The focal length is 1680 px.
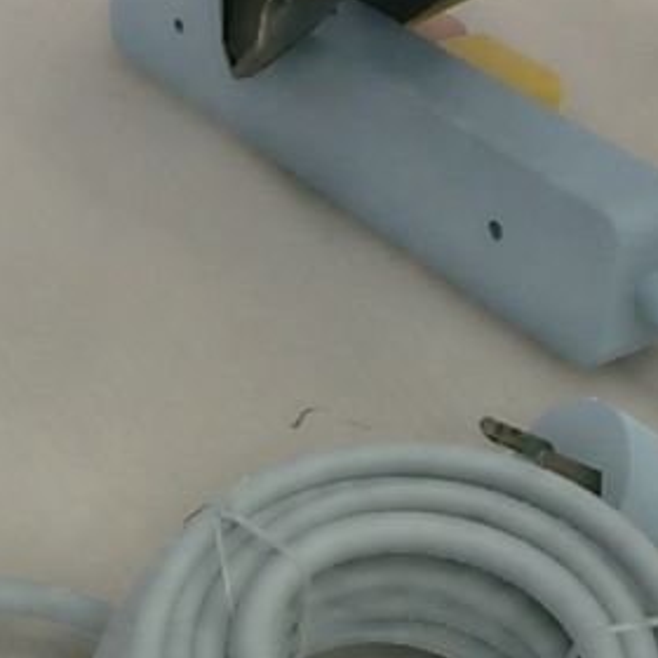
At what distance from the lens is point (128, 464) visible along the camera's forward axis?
373 millimetres

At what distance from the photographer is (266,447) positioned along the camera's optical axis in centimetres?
38.1

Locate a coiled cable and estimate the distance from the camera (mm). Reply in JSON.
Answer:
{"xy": [400, 518], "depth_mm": 294}

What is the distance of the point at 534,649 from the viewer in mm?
297

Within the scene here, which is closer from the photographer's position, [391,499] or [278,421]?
[391,499]

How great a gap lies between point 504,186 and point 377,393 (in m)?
0.061

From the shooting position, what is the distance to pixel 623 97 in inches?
21.67

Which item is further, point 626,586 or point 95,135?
point 95,135

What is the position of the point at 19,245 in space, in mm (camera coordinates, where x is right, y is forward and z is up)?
(-82, 449, 22)

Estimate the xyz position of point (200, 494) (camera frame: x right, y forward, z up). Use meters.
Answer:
(-0.028, 0.365, -0.036)

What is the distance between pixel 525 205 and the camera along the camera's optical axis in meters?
0.412

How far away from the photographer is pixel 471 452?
0.307 m

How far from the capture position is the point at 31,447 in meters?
0.376

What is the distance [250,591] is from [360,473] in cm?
3.7

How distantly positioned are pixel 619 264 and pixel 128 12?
0.703 ft

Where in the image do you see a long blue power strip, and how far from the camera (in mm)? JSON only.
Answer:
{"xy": [501, 179], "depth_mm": 416}

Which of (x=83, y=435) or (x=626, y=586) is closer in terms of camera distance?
(x=626, y=586)

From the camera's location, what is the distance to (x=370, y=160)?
18.02 inches

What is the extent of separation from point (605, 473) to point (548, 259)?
3.56 inches
